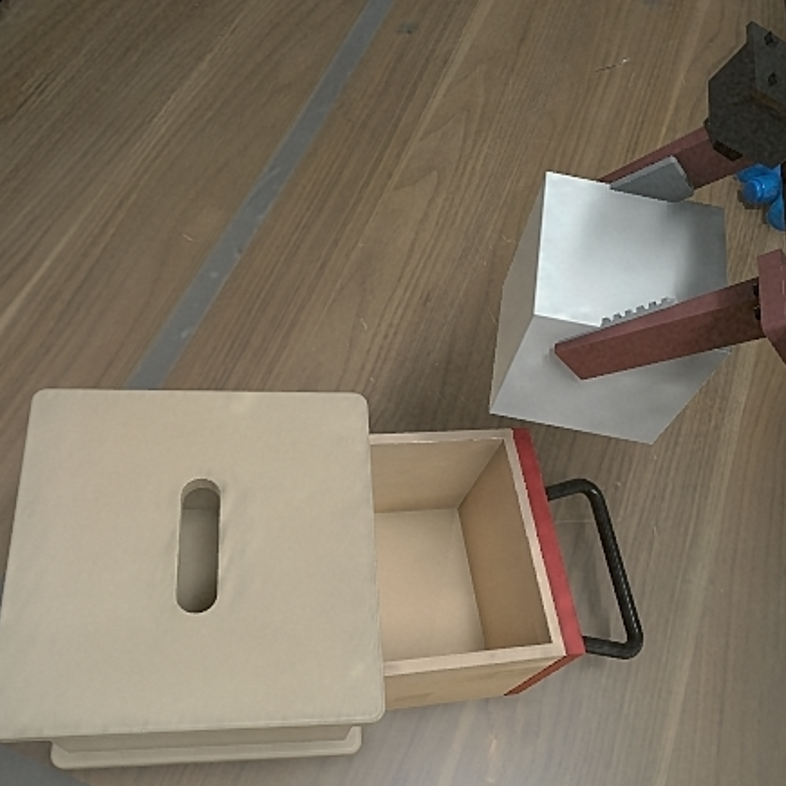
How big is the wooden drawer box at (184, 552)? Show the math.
True span ≈ 18.2 cm
Endpoints: (184, 390), (184, 764)
Apparent span = 764 - 390 = 374 px
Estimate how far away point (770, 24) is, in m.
0.750
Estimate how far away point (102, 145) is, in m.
0.584
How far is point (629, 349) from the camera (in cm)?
26.8
